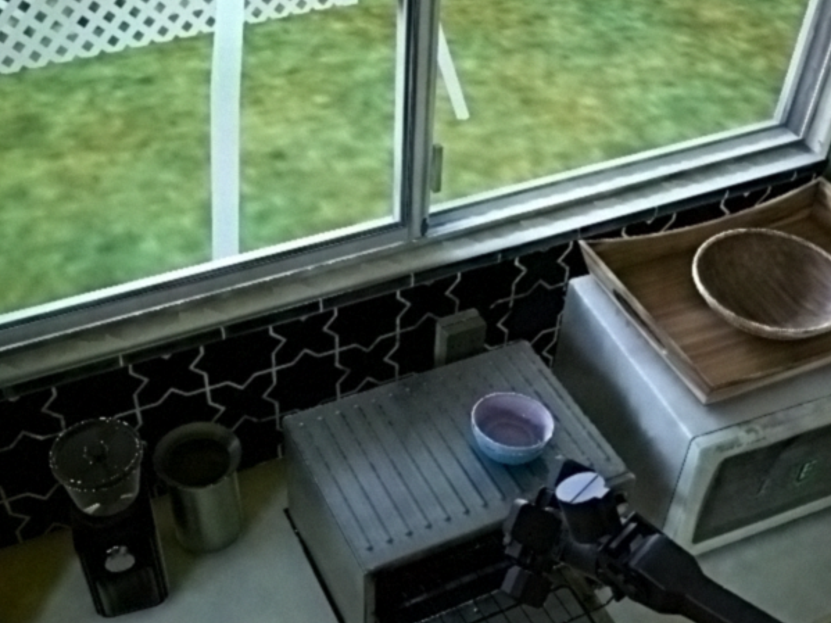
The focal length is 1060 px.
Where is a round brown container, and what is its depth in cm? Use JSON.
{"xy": [815, 289], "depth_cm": 169.5}
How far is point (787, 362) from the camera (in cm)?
160.6
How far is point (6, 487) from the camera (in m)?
1.57
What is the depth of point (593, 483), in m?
1.21
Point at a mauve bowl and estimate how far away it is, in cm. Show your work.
Position in the image: (511, 434)
Opposite edges: (473, 423), (553, 423)
Size in the image = 553 - 473 = 80 px
Physical size ≈ 11.4 cm
Distance from the camera = focal length · physical size / size in the image = 1060 · 11.4 / 80 = 151.1 cm
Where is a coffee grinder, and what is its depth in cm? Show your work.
Position in the image: (106, 533)
Opposite edges: (87, 420), (136, 611)
Size in the image = √((136 - 87)² + (611 - 420)²) = 197 px
Physical size ≈ 30.0 cm
Distance from the camera = focal length · physical size / size in the image = 1060 · 30.0 / 197 = 161.4 cm
